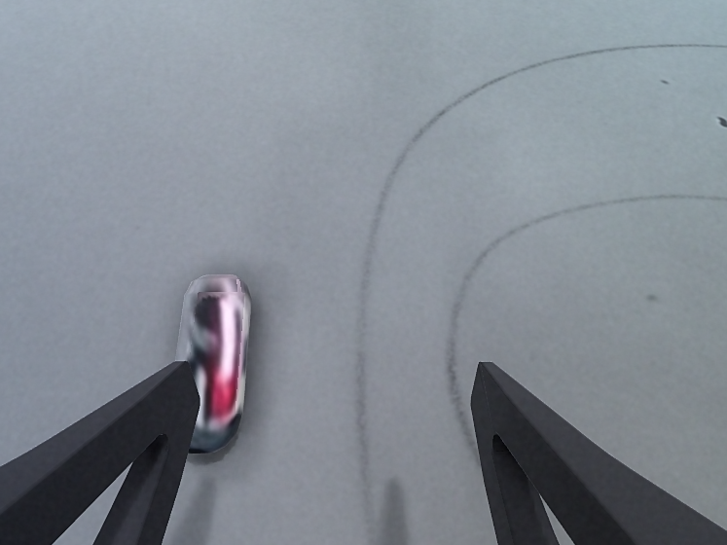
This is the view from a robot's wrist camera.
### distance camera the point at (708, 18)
237mm

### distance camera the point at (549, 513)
140mm

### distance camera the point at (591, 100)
212mm

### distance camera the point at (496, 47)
226mm

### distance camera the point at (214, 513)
138mm

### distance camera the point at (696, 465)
147mm

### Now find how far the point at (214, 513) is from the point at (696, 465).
183mm

